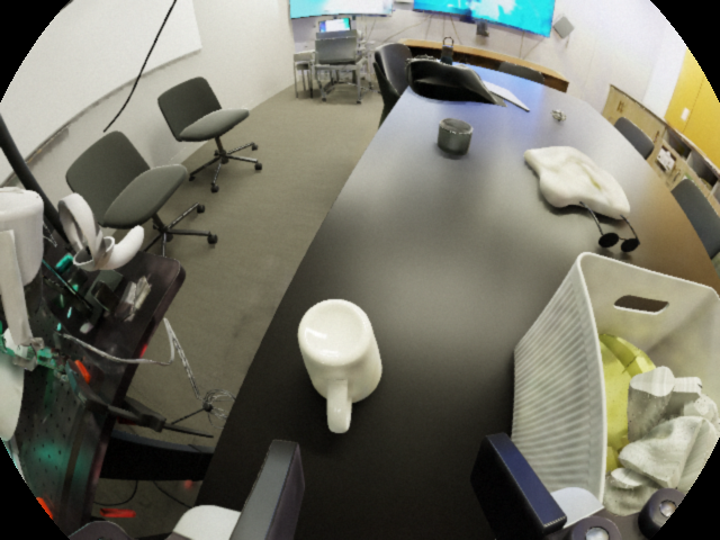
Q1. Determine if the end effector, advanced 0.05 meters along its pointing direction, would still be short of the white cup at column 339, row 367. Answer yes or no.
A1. Yes.

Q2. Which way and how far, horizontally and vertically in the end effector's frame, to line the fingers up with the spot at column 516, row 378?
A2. The gripper should go 6.6 inches to the right and 3.1 inches down.

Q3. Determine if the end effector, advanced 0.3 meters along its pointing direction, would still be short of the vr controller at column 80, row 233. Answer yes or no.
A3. No.

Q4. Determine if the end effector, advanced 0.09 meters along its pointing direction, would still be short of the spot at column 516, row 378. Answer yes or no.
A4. Yes.

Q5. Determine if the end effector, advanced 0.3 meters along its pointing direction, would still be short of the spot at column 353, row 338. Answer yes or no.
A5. No.

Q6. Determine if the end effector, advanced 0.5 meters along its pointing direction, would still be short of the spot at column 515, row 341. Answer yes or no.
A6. No.

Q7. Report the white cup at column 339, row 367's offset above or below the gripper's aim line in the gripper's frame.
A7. Go 0.9 inches down.

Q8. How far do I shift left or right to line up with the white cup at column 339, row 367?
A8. It's 1.0 inches to the left.

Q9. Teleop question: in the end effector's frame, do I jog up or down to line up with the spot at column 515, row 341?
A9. In the tool frame, the vertical direction toward the spot at column 515, row 341 is down.

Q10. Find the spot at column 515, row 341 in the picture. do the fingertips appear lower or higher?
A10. In the picture, the fingertips appear lower than the spot at column 515, row 341.

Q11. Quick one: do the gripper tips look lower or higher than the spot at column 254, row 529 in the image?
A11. In the image, the gripper tips appear higher than the spot at column 254, row 529.

